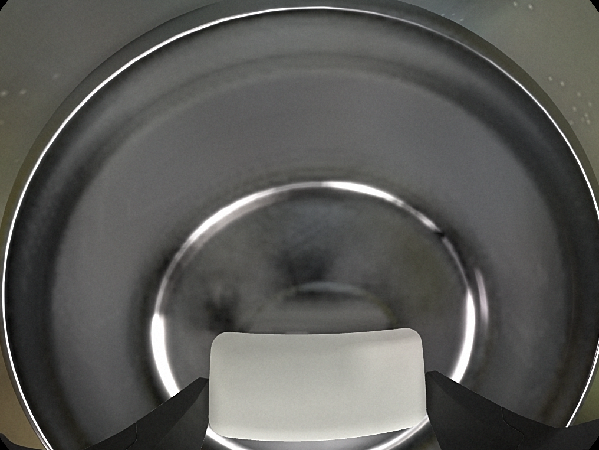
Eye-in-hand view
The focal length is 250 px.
the white soap bar at pixel (361, 383) camera distance - 7.4 cm.
depth reading for pixel (186, 113) - 6.0 cm.
farther from viewpoint pixel (416, 299) vs pixel (414, 385) - Pixel (416, 299).
distance from the white soap bar at pixel (361, 383) to pixel (91, 385) - 11.3 cm.
Distance (pixel (494, 248), pixel (413, 436)) - 11.8 cm.
direct distance pixel (186, 113)–pixel (414, 385) - 11.6 cm.
